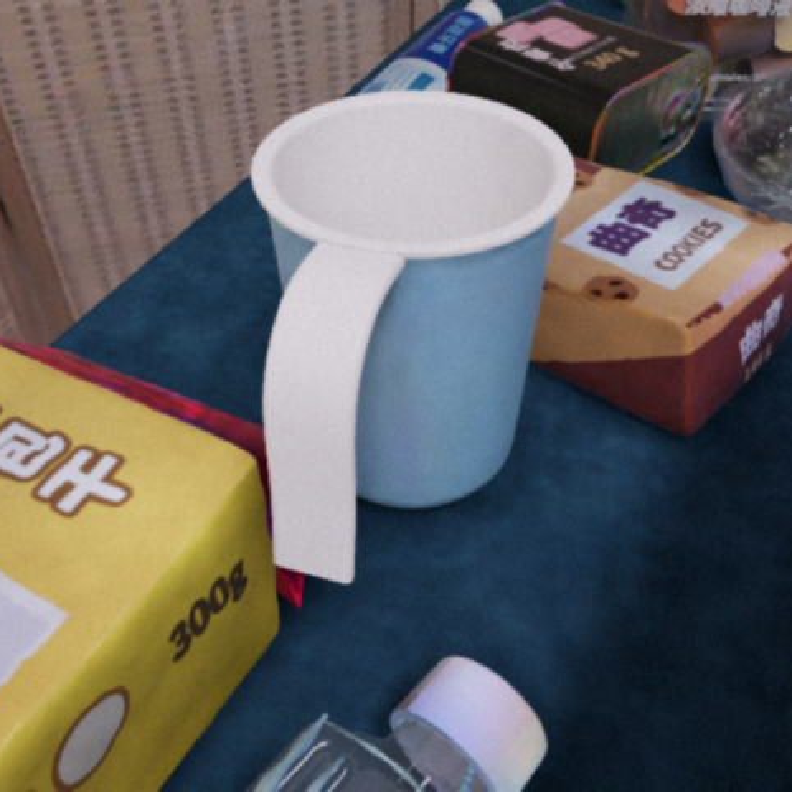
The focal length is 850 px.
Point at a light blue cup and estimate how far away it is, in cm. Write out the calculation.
Location: (408, 414)
Edges: (408, 90), (430, 506)
Size in pixels = sqrt((430 - 408)^2 + (506 - 90)^2) = 417 px
Actual size ≈ 11.9 cm
Depth = focal length * actual size / size in pixels = 850 * 11.9 / 417 = 24.3 cm
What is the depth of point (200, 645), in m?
0.20
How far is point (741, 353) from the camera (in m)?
0.28
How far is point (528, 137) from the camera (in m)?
0.23
